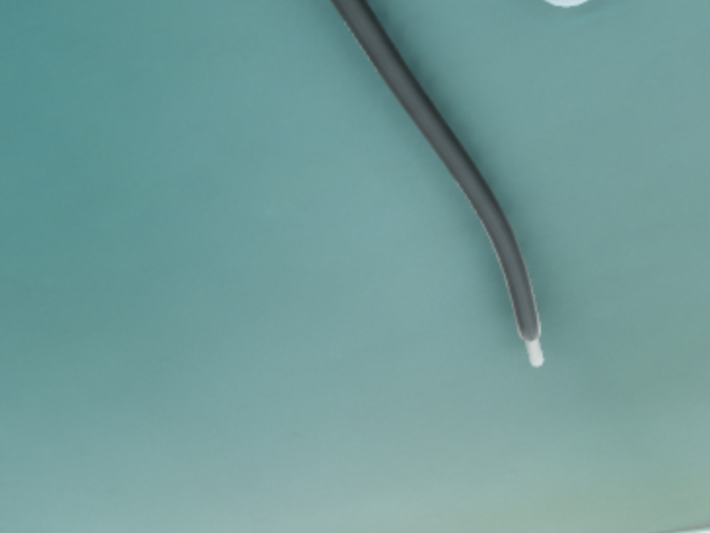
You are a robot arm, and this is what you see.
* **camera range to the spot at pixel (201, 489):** 21.8 centimetres.
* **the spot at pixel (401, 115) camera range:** 13.4 centimetres.
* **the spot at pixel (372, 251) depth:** 15.5 centimetres.
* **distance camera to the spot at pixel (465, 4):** 12.0 centimetres.
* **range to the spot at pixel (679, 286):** 15.5 centimetres.
